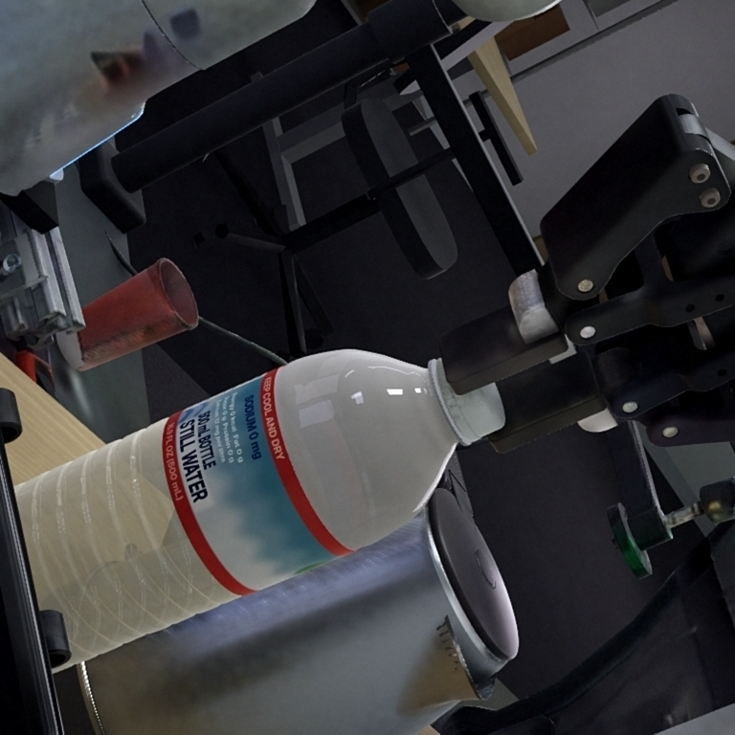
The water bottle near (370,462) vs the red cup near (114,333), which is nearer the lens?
water bottle
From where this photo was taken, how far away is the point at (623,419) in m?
0.535
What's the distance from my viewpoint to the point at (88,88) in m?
0.981
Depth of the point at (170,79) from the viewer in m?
1.002
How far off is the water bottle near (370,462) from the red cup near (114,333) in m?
0.654
